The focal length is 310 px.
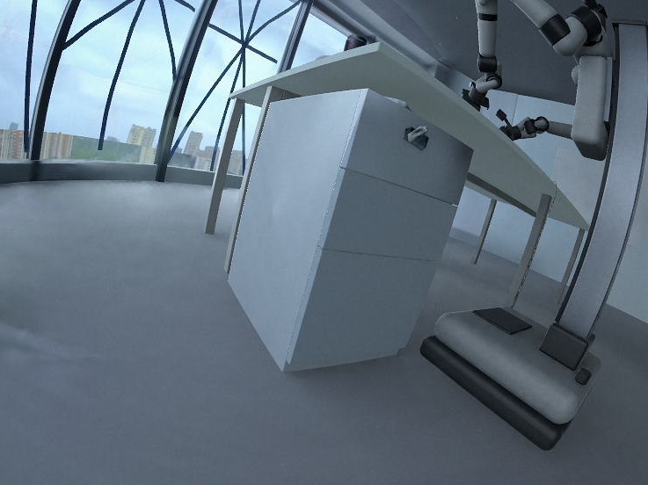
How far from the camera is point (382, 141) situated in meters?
0.589

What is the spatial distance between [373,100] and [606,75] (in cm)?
72.5

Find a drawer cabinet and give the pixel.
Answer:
(437,154)

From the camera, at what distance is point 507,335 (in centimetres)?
73.9

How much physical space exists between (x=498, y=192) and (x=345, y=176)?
6.123ft

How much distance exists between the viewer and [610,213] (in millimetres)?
562

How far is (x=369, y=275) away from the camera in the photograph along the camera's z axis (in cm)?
69.3

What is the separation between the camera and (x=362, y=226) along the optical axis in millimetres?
634

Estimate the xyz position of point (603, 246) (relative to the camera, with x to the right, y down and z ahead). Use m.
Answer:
(0.717, 0.013, 0.576)

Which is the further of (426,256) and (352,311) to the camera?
(426,256)

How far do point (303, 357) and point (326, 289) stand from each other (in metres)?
0.175

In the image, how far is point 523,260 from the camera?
1439 millimetres

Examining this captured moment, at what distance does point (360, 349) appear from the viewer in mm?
770

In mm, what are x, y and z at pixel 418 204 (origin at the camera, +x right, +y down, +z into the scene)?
(221, -89, 700)

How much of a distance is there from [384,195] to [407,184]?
68 mm

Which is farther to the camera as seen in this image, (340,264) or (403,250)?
(403,250)

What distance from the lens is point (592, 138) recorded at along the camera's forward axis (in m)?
0.582
